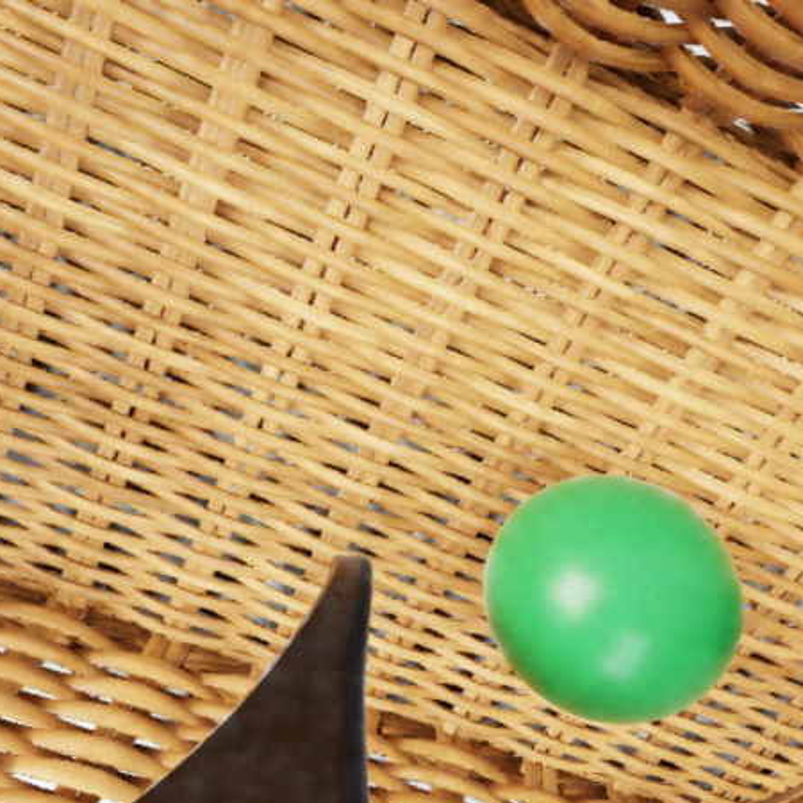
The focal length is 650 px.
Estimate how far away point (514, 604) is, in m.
0.105
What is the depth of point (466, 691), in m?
0.157
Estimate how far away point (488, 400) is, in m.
0.129
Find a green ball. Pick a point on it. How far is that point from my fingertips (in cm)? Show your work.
Where the fingertips would meet: at (597, 607), depth ~ 11.0 cm
Green ball: at (637, 589), depth ~ 9.5 cm
Forward = object depth - fingertip depth = 9.5 - 11.0 = -1.5 cm
Right of the fingertips ~ 0.0 cm
Down from the fingertips ~ -0.7 cm
Total distance = sqrt(forward**2 + right**2 + down**2) = sqrt((-1.5)**2 + 0.0**2 + (-0.7)**2) = 1.7 cm
